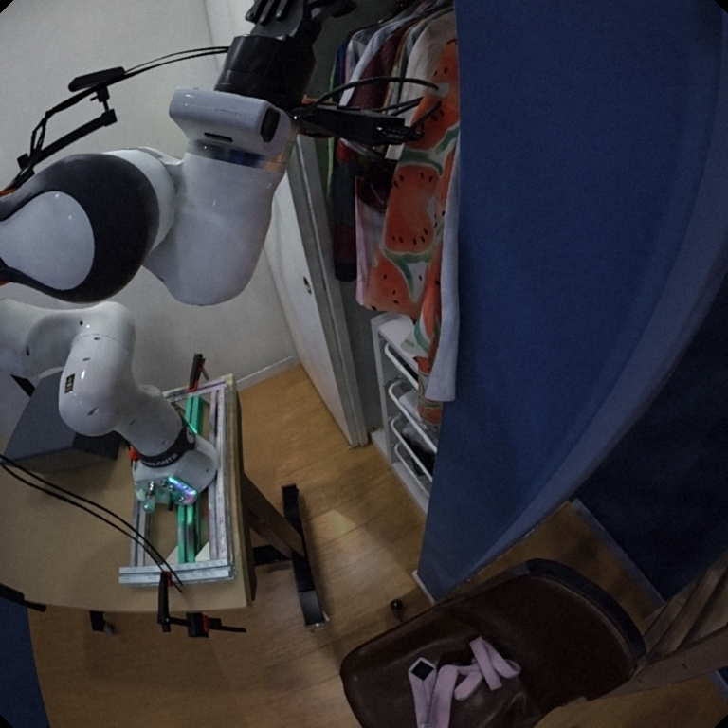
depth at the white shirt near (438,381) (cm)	28.0
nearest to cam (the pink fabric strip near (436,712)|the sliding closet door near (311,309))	pink fabric strip
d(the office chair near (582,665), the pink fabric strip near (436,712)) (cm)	38.2
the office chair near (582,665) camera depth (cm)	41.4
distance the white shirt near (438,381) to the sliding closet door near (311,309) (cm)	93.7
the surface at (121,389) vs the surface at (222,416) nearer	surface at (121,389)
